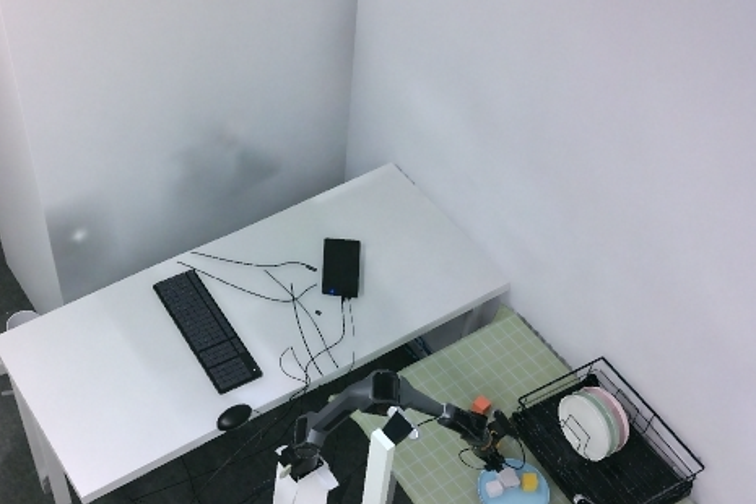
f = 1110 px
In this image, which is closer: the black rectangular box at (340, 256) or the white plate at (592, 420)? Use a full sentence.
The nearer to the camera, of the black rectangular box at (340, 256) and the white plate at (592, 420), is the white plate.
need width of the keyboard at (174, 295)
Use a full sentence.
The keyboard at (174, 295) has a width of 0.14 m.
How far does the camera sit from the keyboard at (174, 295)? Use a full sentence.
From where the picture was taken, the keyboard at (174, 295) is about 3.24 m away.
